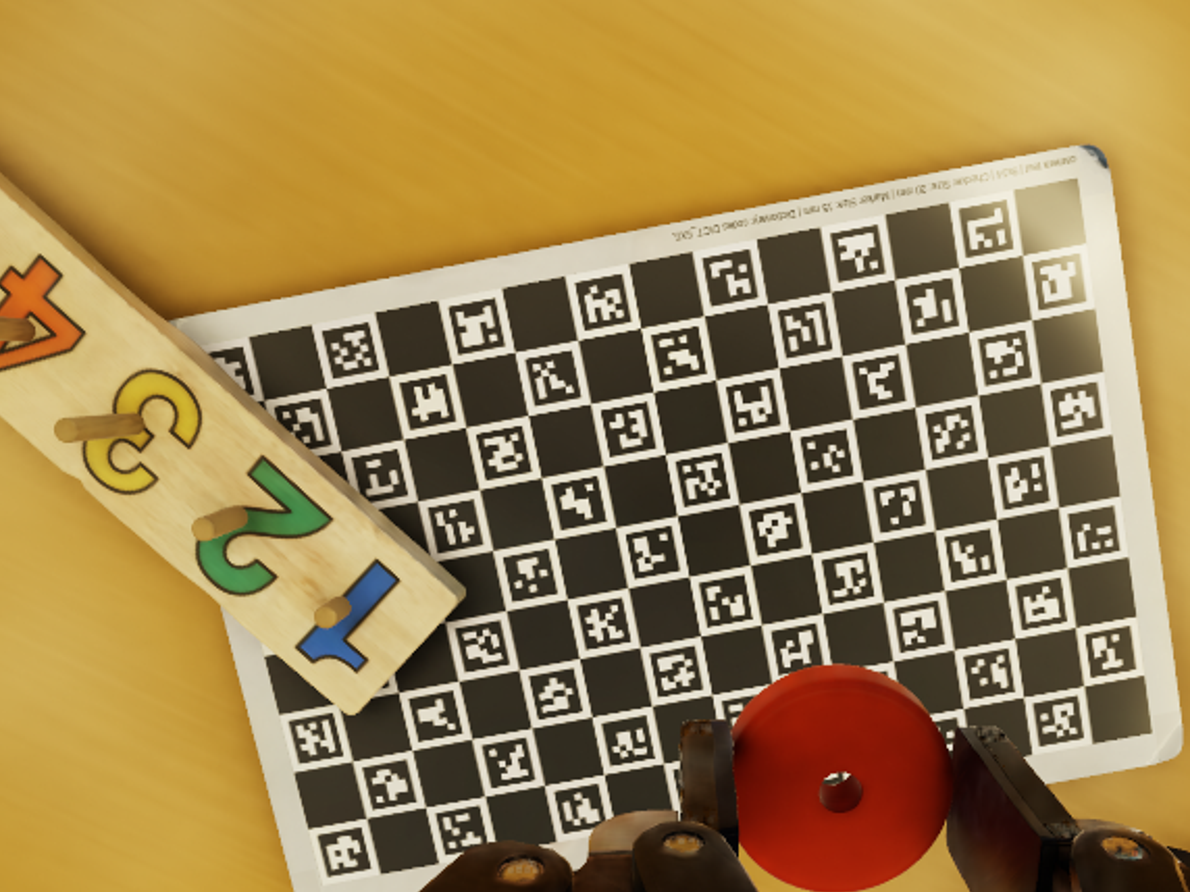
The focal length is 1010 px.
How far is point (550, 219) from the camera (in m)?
0.315
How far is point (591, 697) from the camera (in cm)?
33.0
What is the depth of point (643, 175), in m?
0.313
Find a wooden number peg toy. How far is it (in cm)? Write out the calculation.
Location: (100, 387)
Edges: (72, 476), (193, 340)
Size in pixels = sqrt((193 - 72)**2 + (476 - 340)**2) = 182 px
True size ~ 5.5 cm
Depth = focal length * true size / size in pixels = 1010 * 5.5 / 182 = 30.5 cm
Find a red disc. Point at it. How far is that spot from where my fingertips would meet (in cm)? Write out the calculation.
Where the fingertips would meet: pixel (835, 776), depth ~ 16.6 cm
Red disc: pixel (845, 818), depth ~ 16.1 cm
Forward = object depth - fingertip depth = 16.1 - 16.6 = -0.5 cm
Right of the fingertips ~ 0.1 cm
Down from the fingertips ~ 0.5 cm
Total distance = sqrt(forward**2 + right**2 + down**2) = sqrt((-0.5)**2 + 0.1**2 + 0.5**2) = 0.7 cm
